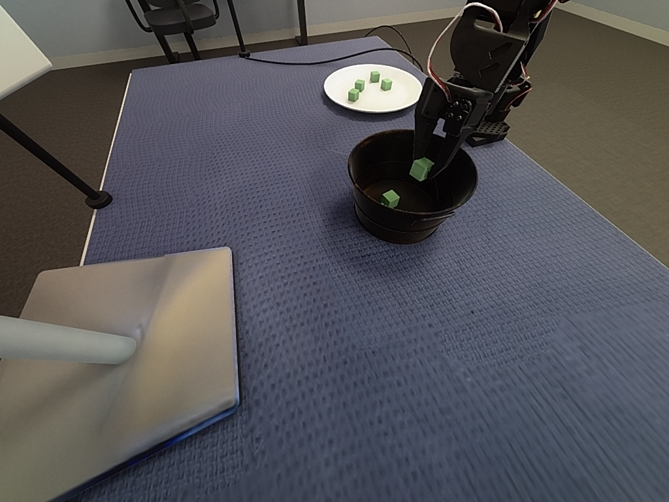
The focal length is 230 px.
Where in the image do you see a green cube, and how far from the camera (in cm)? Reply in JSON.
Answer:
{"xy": [419, 168], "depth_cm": 29.3}

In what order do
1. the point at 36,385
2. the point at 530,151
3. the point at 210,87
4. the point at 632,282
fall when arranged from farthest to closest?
1. the point at 530,151
2. the point at 210,87
3. the point at 632,282
4. the point at 36,385

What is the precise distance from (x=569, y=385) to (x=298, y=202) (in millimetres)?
419

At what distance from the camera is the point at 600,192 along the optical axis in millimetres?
1401

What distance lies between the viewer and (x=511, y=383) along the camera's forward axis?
25.0 centimetres

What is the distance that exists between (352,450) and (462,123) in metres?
0.344

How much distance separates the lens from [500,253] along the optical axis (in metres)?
0.335

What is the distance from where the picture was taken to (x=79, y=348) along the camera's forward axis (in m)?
0.205

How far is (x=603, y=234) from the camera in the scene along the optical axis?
35.1 centimetres

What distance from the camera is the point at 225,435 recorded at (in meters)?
0.227

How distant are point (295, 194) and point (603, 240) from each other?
19.38 inches

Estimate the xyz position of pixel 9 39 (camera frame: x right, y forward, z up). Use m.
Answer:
(-0.230, 0.160, 0.150)

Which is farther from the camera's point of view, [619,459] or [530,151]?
[530,151]

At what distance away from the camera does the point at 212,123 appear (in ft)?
1.695

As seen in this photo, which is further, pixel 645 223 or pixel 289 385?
pixel 645 223

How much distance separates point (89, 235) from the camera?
364mm

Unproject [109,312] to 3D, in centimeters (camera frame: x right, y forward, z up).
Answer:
(-27.7, 27.8, -7.6)

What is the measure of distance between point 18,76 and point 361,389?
391mm
